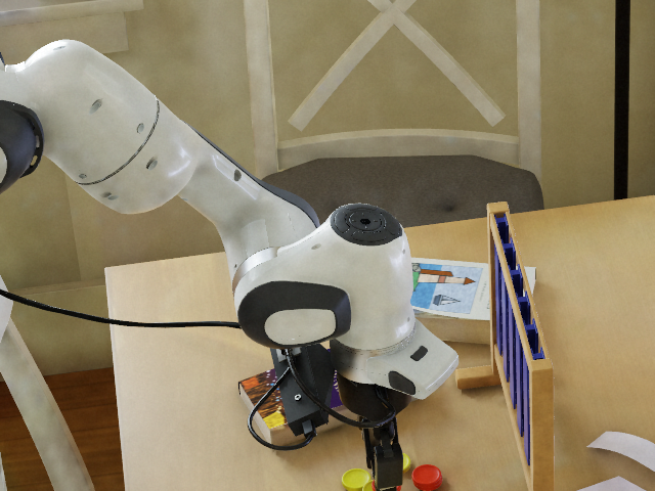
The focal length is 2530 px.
Q: the depth at the blue slatted rack at pixel [508, 304]?
A: About 2.7 meters from the camera.
Q: whats closer to the camera the red disc at pixel [422, 480] or the spot at pixel [67, 73]
A: The spot at pixel [67, 73], I think.
Q: Which one is deeper in the image, the spot at pixel [580, 402] or the spot at pixel [362, 18]?
A: The spot at pixel [362, 18] is farther.
